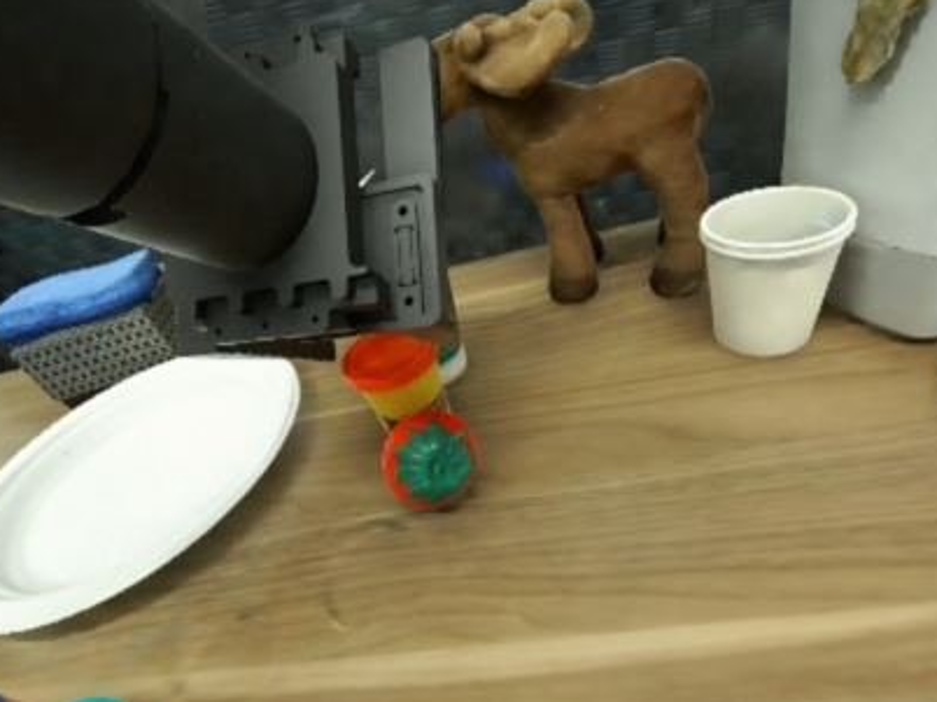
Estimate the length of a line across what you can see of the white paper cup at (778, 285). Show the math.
Physical size ~ 8.3 cm
Edge pixels: (778, 187), (778, 354)
Size in the image = 354 - 187 = 167 px
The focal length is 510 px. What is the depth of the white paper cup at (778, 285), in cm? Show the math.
Depth = focal length * physical size / size in the image = 510 * 8.3 / 167 = 25.3 cm
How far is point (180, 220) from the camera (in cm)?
12.9
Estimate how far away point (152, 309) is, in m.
0.393
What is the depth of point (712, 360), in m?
0.271
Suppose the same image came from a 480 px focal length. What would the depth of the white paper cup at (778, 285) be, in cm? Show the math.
Depth = focal length * physical size / size in the image = 480 * 8.3 / 167 = 23.9 cm
